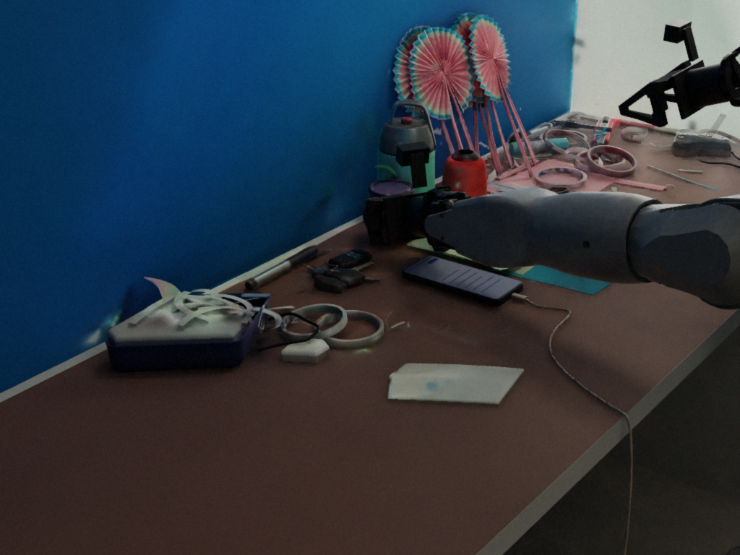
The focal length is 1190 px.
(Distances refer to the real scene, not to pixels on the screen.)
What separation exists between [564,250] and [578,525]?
114.6cm

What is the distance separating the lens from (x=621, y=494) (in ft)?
8.14

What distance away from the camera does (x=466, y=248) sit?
1.52 m

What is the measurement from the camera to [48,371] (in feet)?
4.72

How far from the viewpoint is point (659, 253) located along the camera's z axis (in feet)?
4.17

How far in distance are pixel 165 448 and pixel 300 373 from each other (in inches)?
8.40

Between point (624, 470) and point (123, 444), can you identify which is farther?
point (624, 470)

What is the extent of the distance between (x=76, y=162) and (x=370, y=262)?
483 mm

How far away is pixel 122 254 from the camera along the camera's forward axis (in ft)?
4.90

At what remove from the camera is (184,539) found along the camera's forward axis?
114.1 centimetres

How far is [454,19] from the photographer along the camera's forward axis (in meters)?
1.97

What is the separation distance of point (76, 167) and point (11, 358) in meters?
0.24

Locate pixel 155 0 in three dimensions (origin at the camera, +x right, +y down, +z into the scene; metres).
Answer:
(-0.258, -0.334, 1.432)

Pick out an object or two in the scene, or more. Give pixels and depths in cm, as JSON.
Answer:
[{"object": "paper fan", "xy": [453, 56], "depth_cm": 193.1}, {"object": "dark glue gun", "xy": [702, 144], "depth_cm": 215.3}, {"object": "smartphone", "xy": [459, 282], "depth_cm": 164.5}, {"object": "white paper", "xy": [493, 379], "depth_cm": 141.1}, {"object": "keys", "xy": [320, 277], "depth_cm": 164.5}]

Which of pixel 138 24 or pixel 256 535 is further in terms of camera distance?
pixel 138 24

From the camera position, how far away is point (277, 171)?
1700 millimetres

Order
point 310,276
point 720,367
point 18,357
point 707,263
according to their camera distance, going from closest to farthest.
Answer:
point 707,263 < point 18,357 < point 310,276 < point 720,367

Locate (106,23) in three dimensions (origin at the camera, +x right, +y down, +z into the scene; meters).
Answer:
(-0.306, -0.295, 1.380)
